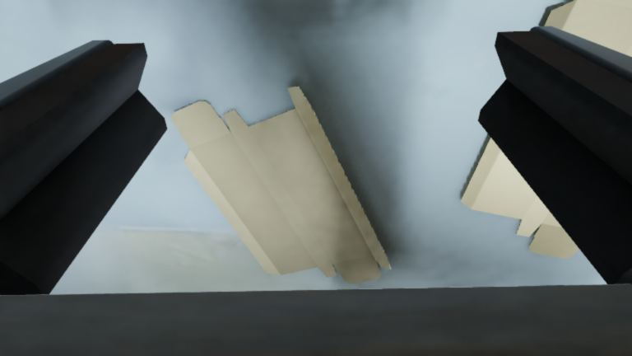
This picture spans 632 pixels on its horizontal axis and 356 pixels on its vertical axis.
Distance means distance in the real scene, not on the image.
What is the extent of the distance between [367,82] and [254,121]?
0.058m

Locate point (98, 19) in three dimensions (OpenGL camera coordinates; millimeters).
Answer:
(-97, 70, -171)

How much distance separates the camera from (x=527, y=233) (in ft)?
0.674

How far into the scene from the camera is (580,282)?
222mm

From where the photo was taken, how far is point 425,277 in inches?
9.35

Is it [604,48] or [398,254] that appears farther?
[398,254]

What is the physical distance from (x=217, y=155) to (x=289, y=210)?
0.050 meters

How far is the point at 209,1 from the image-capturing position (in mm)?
160

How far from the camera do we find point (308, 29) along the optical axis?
0.529 ft

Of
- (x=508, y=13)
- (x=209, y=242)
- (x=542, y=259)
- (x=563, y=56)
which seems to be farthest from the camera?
(x=209, y=242)

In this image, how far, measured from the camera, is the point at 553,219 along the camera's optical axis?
0.649 ft

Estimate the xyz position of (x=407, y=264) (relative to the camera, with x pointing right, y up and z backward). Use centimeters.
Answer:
(5.5, -5.2, -23.3)

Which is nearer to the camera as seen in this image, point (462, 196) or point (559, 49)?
point (559, 49)

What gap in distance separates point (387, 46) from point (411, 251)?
0.121m

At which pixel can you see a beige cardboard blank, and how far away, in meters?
(272, 212), 0.222 meters

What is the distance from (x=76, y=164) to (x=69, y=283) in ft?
0.929

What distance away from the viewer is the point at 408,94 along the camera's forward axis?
0.172 metres

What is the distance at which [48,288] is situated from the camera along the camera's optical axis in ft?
0.181
